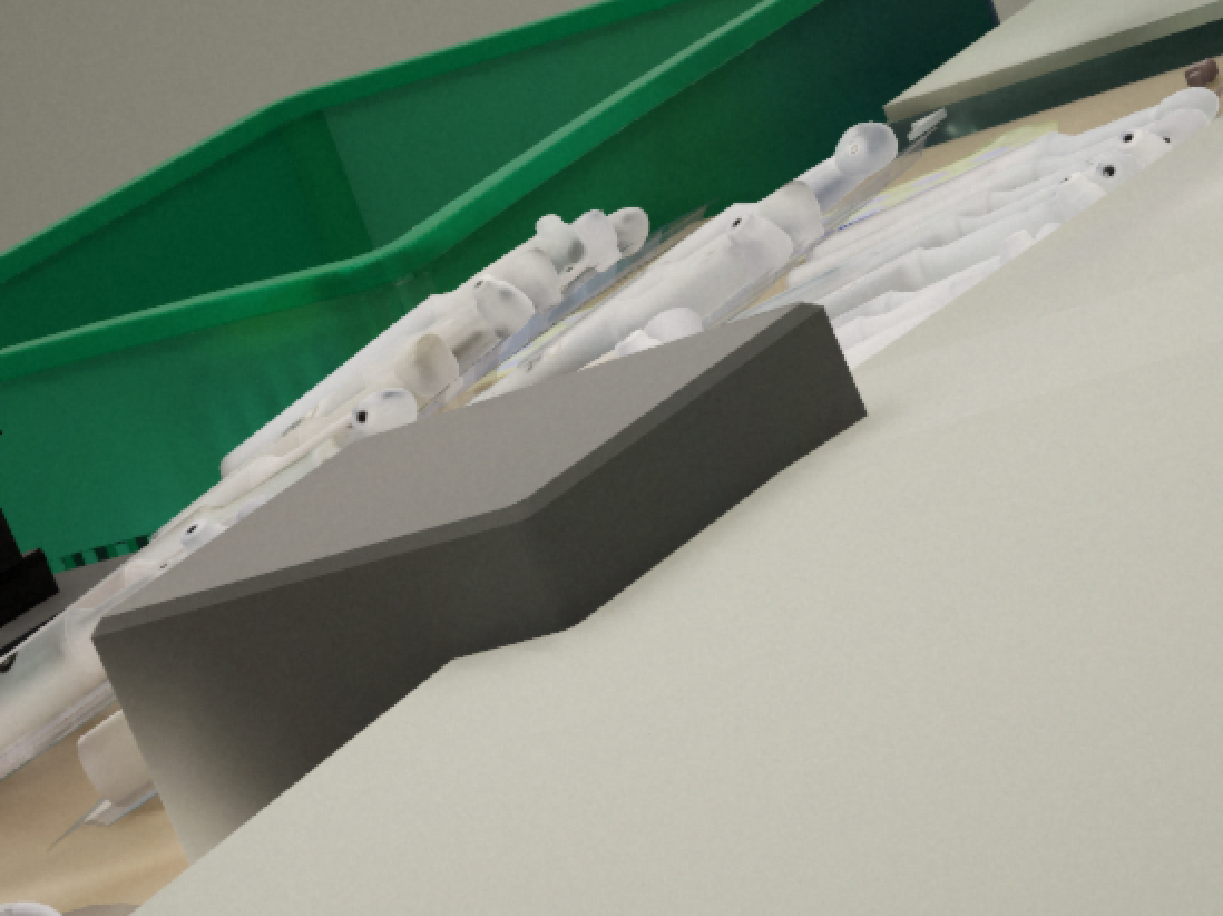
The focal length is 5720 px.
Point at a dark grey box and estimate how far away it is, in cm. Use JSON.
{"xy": [705, 429], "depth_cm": 167.0}
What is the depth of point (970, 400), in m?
1.694
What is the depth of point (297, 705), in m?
1.656
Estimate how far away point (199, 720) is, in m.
1.678
